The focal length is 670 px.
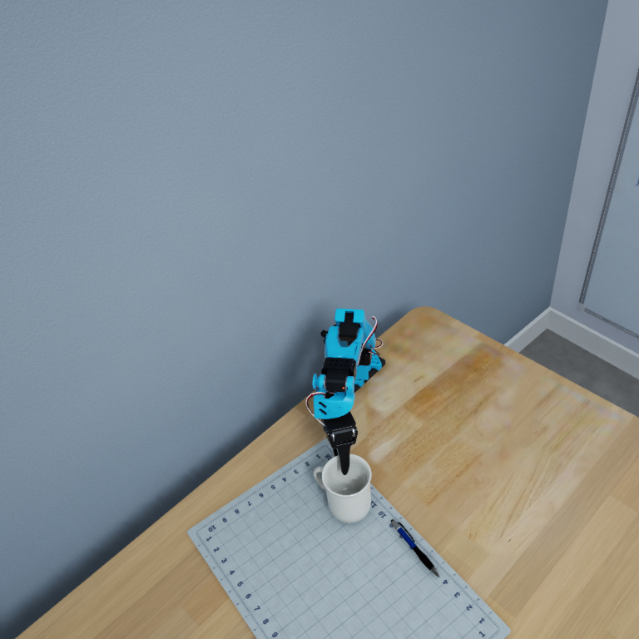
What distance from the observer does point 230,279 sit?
126.6 cm

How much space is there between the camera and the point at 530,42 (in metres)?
1.550

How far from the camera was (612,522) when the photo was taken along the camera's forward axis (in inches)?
43.36

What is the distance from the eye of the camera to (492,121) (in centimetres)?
160.2

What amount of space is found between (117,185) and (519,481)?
0.827 metres

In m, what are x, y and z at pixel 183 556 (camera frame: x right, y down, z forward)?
(-0.229, 0.398, 1.130)

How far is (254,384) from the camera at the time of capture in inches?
57.86

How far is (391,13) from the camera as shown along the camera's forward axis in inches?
47.87

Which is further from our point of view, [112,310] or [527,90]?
[527,90]

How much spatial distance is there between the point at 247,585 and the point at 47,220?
0.642 meters

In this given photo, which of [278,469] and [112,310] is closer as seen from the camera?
[112,310]

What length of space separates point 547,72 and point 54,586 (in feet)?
5.295

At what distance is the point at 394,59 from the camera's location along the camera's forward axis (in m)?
1.278

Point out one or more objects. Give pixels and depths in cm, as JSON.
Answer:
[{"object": "pen", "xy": [413, 547], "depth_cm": 108.9}, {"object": "white mug", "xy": [355, 505], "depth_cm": 109.7}]

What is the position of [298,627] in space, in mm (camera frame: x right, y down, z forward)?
(-32, 469, 1023)

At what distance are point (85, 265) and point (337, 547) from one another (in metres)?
0.608

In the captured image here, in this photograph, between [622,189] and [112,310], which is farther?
[622,189]

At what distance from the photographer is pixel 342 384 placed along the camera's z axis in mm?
1041
